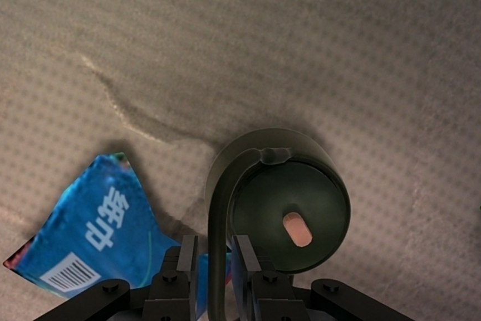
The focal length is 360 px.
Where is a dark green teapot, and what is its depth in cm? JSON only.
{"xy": [303, 198], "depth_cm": 20.4}
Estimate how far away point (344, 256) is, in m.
0.283
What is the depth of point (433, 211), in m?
0.277
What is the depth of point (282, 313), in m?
0.090
